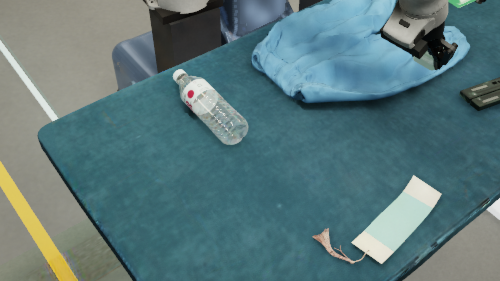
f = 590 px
Could a parallel gripper set to 0.08 m close around the clear plastic bottle at (227, 130)? Write 1 for yes and 0 for no. 1
What's the range from the camera to the pale green bookmark? The camera is separated from the pale green bookmark by 1.113 m.
